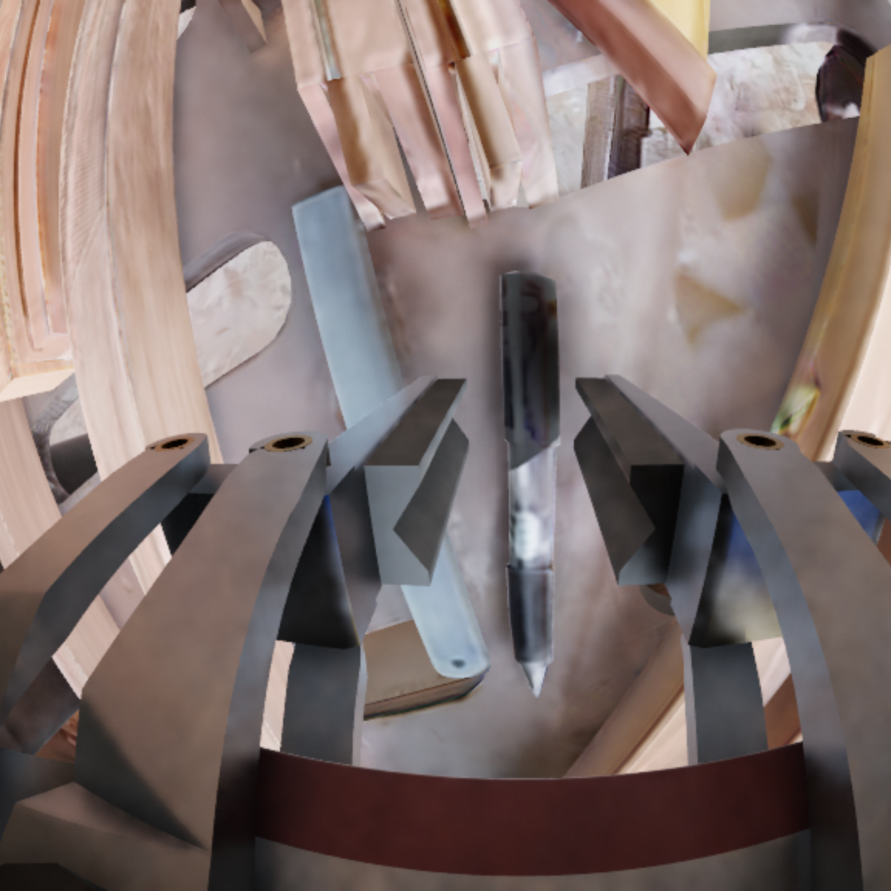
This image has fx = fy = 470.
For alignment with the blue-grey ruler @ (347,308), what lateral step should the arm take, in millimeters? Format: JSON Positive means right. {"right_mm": -51}
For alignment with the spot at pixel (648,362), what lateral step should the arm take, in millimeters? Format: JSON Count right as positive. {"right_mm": 38}
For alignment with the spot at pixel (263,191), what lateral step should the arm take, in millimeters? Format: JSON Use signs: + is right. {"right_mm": -83}
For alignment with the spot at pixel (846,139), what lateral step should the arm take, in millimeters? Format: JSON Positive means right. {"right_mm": 117}
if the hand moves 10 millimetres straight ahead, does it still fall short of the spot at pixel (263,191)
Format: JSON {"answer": true}
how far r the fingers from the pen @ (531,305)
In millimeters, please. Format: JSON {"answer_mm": 29}
